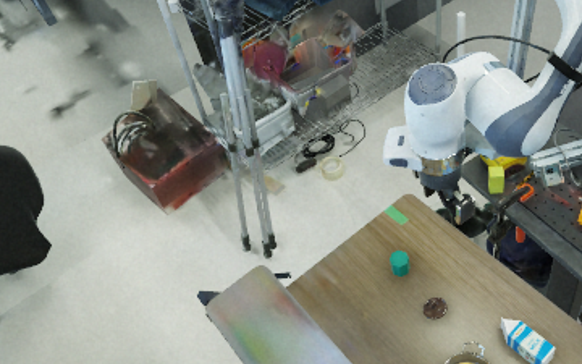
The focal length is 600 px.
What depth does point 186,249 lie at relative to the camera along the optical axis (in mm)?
2310

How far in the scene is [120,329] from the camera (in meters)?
2.15

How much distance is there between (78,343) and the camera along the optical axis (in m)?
2.15

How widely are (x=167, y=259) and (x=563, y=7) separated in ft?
5.96

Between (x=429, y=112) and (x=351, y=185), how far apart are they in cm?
153.6

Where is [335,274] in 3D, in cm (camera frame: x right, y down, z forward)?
(9.7, 19.6, 129.7)

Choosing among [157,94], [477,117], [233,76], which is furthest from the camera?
[157,94]

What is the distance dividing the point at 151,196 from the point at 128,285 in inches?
13.99

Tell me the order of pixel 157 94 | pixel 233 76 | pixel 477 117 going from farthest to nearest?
pixel 157 94 → pixel 233 76 → pixel 477 117

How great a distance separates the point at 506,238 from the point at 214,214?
113.5cm

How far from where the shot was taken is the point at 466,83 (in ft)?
2.71

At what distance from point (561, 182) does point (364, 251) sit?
461mm

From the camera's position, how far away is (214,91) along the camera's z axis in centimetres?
232.0

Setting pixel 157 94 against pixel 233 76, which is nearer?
pixel 233 76

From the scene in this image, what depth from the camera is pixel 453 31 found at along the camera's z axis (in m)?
2.84

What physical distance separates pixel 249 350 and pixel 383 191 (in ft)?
4.29

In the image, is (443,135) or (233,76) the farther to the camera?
(233,76)

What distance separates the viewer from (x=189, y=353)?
2.03 metres

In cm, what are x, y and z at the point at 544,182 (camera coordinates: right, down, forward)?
(56.1, 0.1, 128.4)

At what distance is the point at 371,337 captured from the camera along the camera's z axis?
1188mm

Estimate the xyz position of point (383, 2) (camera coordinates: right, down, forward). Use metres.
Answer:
(0.419, -0.811, 2.660)

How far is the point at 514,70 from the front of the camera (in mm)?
1249
